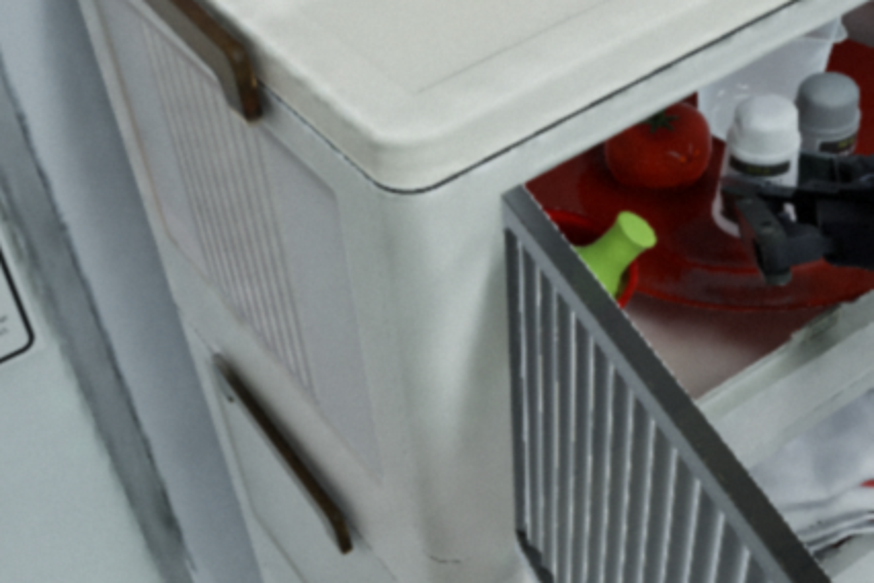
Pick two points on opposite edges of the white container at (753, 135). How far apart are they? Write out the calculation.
True size ~ 3.7 cm
Endpoints: (726, 131), (799, 143)
Apparent size = sqrt((799 - 726)**2 + (143 - 131)**2) = 74 px
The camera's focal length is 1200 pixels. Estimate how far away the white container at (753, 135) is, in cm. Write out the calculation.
Depth = focal length * true size / apparent size = 1200 * 3.7 / 74 = 60.0 cm
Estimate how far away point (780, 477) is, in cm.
82.2
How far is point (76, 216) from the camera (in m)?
0.679
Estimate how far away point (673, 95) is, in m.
0.398
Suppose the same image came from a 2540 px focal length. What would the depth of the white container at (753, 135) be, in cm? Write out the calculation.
Depth = focal length * true size / apparent size = 2540 * 3.7 / 74 = 127.0 cm
